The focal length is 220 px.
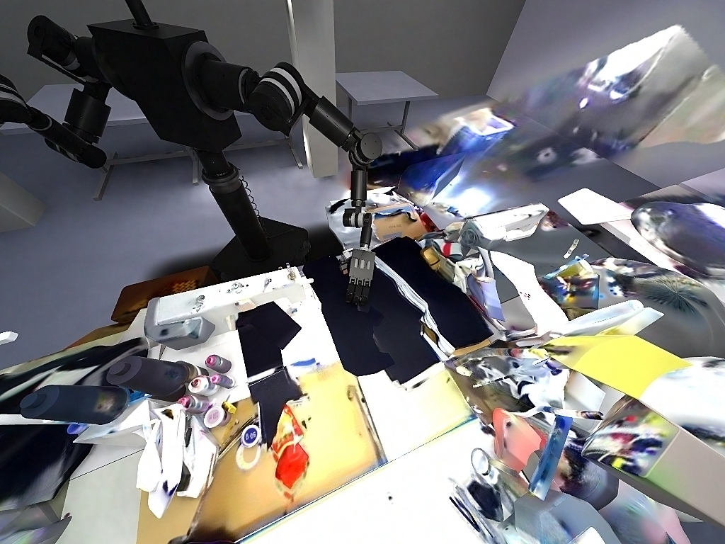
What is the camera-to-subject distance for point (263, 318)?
101.5 centimetres

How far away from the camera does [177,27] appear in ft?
2.468

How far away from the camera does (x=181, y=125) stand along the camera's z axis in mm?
875

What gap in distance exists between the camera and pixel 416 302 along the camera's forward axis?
1.085m

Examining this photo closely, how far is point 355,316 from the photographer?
1.043m

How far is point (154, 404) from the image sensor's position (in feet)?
2.164

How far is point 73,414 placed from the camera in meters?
0.477

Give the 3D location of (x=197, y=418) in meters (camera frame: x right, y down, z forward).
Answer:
(-0.577, 0.512, 0.763)

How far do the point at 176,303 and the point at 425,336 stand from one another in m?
1.017

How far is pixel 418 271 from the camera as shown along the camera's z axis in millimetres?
1199

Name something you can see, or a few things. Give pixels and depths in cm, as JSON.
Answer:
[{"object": "white sewing machine", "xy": [298, 299], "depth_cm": 99.5}, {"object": "red packet", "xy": [284, 468], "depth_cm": 72.0}, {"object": "dark fabric panel", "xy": [330, 285], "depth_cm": 113.9}, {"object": "thread cone", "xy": [81, 397], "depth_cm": 48.7}, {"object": "white paper packet", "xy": [204, 448], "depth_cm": 71.2}]

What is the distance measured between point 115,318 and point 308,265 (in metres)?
1.092

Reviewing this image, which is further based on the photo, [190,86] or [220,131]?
[220,131]

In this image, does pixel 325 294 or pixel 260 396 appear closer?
pixel 260 396

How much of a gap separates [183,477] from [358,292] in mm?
794

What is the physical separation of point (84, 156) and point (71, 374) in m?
0.915

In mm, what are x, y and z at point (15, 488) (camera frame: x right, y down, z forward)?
(-929, 580, 584)
